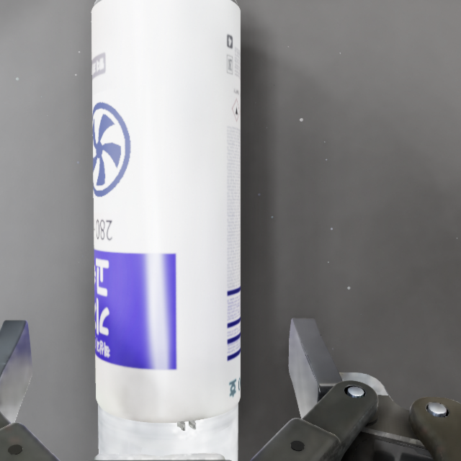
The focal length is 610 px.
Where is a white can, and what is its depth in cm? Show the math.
Location: (163, 307)
Opposite edges: (93, 211), (240, 211)
Size in the image = 240 - 93 = 147 px
Actual size ~ 5.7 cm
Depth = focal length * actual size / size in the image = 610 * 5.7 / 147 = 23.7 cm
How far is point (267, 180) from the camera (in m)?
0.281
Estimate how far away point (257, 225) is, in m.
0.282
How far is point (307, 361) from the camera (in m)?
0.173
